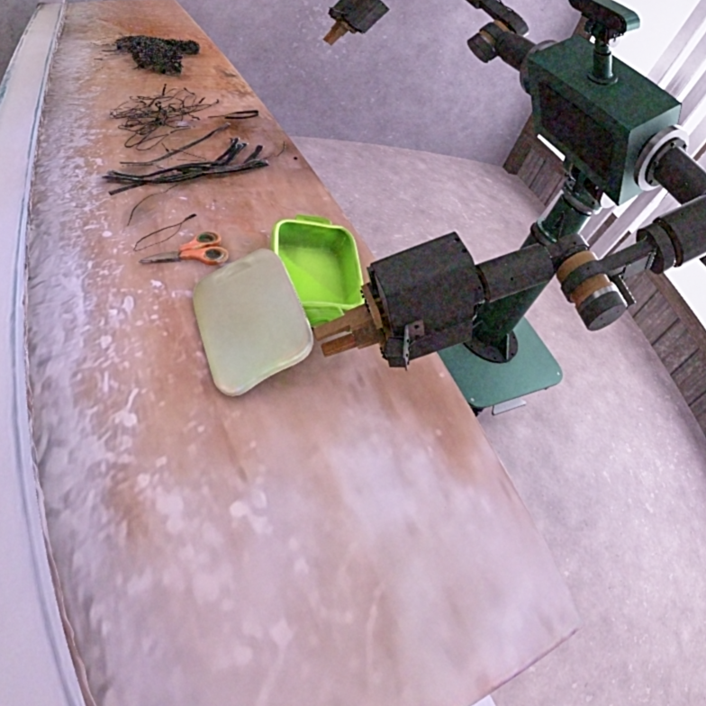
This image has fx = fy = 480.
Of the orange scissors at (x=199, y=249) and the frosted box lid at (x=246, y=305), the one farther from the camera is the orange scissors.
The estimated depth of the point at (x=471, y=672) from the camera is 37.4 centimeters.
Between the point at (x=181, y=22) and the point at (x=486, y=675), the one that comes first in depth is the point at (x=486, y=675).
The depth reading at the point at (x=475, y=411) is 154.1 centimeters.
